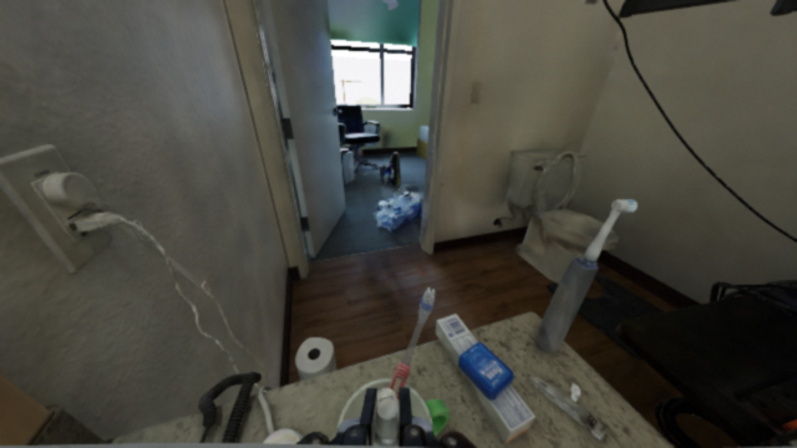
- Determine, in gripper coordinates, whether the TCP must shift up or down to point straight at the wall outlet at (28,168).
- up
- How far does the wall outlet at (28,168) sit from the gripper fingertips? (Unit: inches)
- 14.7in
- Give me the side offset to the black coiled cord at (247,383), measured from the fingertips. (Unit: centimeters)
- left 16.7cm
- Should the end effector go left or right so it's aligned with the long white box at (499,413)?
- right
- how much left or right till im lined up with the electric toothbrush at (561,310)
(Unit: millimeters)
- right 209mm
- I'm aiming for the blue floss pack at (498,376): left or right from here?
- right
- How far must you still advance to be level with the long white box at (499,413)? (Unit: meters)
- 0.090m
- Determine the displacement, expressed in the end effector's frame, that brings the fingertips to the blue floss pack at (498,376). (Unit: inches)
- right 4.6in; down 1.4in; forward 4.1in
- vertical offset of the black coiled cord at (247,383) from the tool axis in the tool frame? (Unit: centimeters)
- down 5.1cm
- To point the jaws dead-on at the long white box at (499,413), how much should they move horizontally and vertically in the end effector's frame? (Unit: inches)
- right 4.4in; down 2.6in
